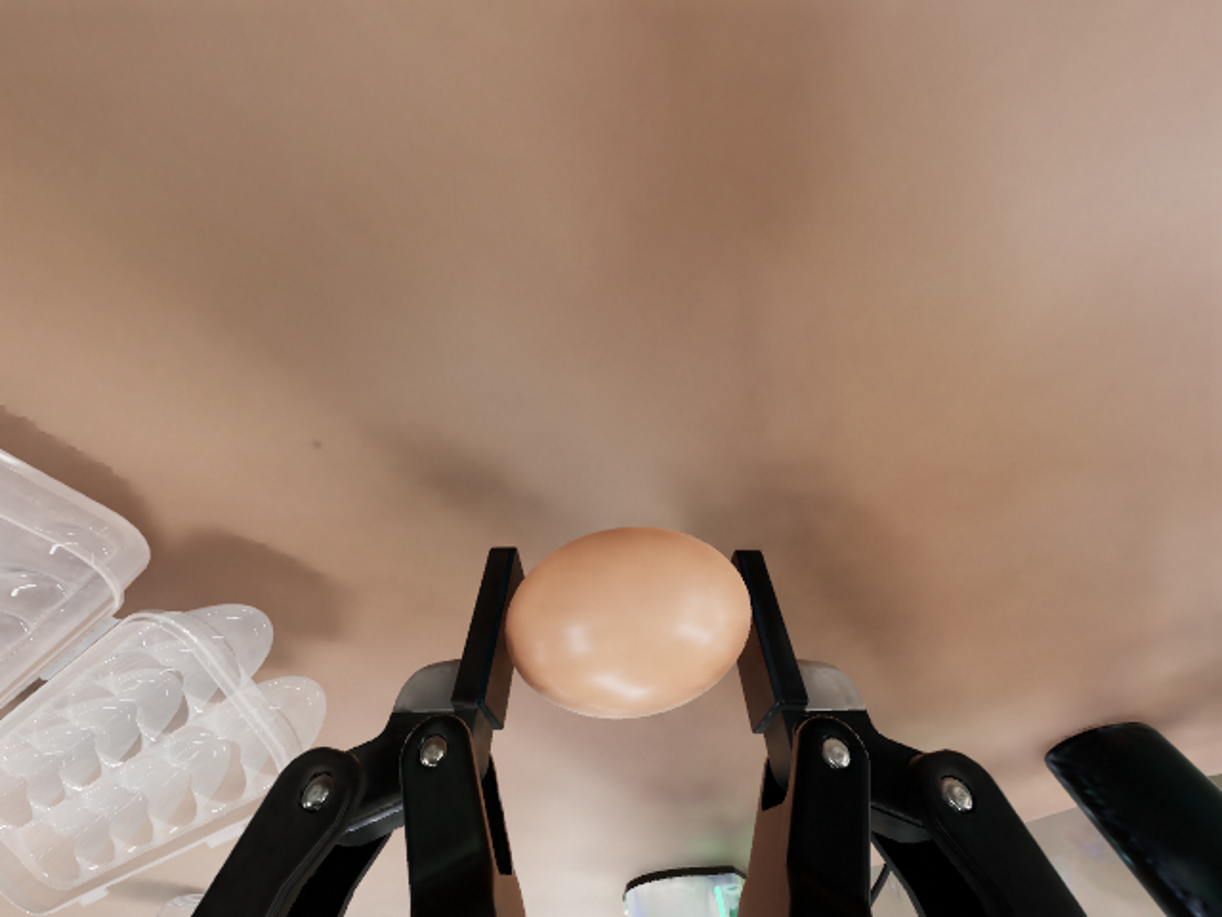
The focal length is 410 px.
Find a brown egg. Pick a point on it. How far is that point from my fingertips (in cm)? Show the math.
Where the fingertips would meet: pixel (624, 557), depth ≈ 11.9 cm
Brown egg: pixel (627, 660), depth ≈ 8.2 cm
Ahead = object depth - fingertip depth = 8.2 - 11.9 = -3.7 cm
Right of the fingertips ≈ -0.1 cm
Down from the fingertips ≈ 1.2 cm
Total distance = √(ahead² + right² + down²) = √((-3.7)² + (-0.1)² + 1.2²) = 3.9 cm
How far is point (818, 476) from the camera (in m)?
0.201
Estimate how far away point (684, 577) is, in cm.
8.8
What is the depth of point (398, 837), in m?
0.431
